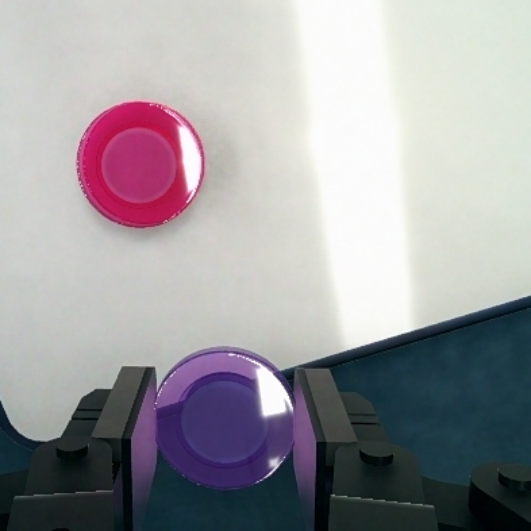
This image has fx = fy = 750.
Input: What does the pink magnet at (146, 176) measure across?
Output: About 3.0 cm
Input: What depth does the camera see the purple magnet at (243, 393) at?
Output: About 15.2 cm
